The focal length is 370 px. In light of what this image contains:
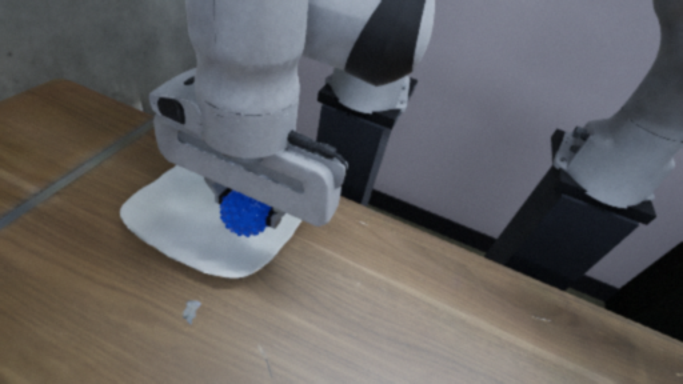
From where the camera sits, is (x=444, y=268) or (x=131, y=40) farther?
(x=131, y=40)

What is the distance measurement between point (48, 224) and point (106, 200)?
0.225 ft

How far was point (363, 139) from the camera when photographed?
0.787m

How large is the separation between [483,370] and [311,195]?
0.292 meters

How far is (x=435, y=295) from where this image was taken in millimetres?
491

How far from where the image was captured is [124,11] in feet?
2.490

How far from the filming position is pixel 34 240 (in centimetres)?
44.9

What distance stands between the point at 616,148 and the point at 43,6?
0.998 meters

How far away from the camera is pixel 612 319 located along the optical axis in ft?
1.684

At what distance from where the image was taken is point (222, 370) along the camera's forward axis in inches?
15.07

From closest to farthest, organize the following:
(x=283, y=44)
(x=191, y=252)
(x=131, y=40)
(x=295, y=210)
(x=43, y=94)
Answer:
(x=283, y=44), (x=295, y=210), (x=191, y=252), (x=43, y=94), (x=131, y=40)

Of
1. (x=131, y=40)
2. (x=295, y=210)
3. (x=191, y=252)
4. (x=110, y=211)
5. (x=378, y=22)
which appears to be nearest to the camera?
(x=378, y=22)

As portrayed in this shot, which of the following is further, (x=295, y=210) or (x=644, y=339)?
(x=644, y=339)

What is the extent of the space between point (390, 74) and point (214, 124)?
0.512 feet

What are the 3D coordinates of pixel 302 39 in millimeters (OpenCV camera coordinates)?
(-30, -116, 281)

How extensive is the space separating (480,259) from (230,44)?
457mm

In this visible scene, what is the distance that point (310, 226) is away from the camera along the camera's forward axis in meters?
0.539

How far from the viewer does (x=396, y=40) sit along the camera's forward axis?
296 mm

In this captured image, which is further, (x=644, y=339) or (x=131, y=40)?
(x=131, y=40)

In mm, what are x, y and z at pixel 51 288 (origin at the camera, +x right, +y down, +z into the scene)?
(-323, 108, 412)

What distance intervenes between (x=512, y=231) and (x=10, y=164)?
964 millimetres

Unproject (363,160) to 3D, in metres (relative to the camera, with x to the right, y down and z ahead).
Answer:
(0.049, -0.070, 0.822)

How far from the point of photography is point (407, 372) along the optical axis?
1.356 ft
